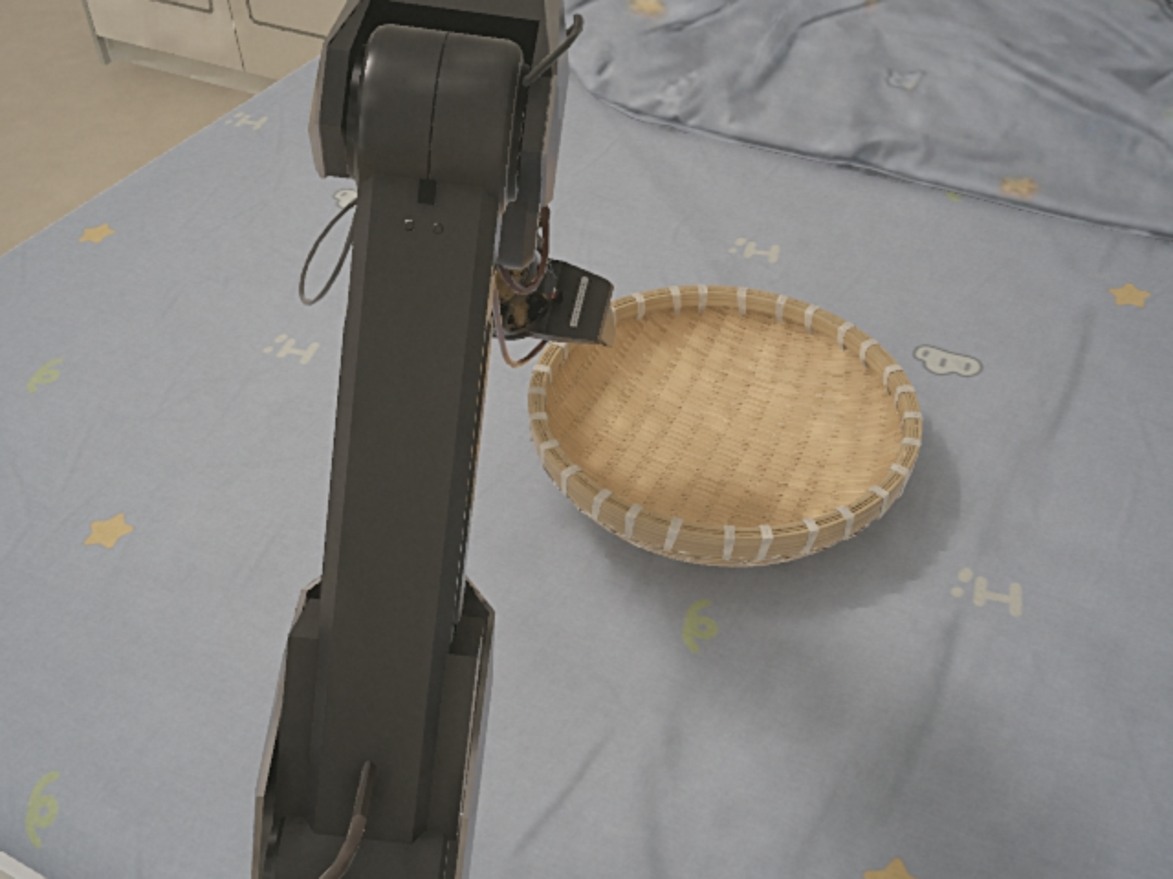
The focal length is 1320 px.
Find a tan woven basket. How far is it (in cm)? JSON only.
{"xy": [750, 418], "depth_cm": 104.0}
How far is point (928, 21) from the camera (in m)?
1.460
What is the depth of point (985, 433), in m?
1.022
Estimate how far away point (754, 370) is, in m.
1.063
